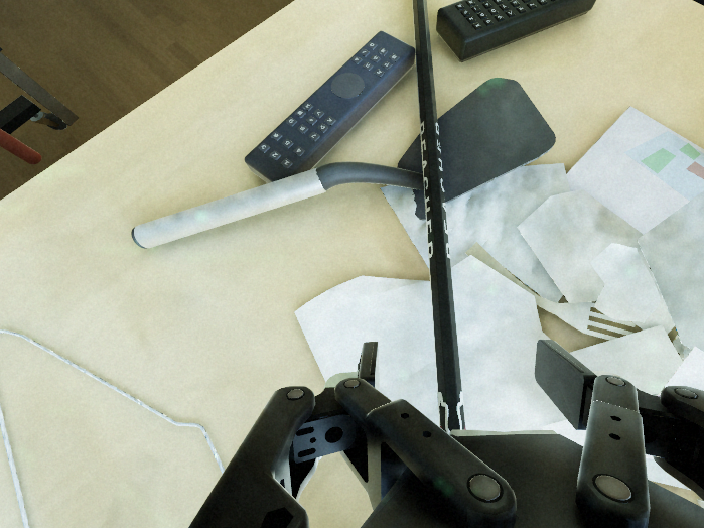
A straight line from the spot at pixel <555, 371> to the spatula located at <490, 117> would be 0.222 m long.
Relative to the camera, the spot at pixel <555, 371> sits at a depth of 0.129 m.
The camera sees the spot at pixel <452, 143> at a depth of 0.283 m.
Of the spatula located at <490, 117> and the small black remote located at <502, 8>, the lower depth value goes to the spatula.
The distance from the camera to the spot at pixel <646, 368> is 0.198 m.
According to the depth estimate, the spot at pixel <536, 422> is 0.212 m from the camera.
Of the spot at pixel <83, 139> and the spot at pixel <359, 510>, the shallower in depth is the spot at pixel <359, 510>.
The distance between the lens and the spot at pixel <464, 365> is 0.232 m.
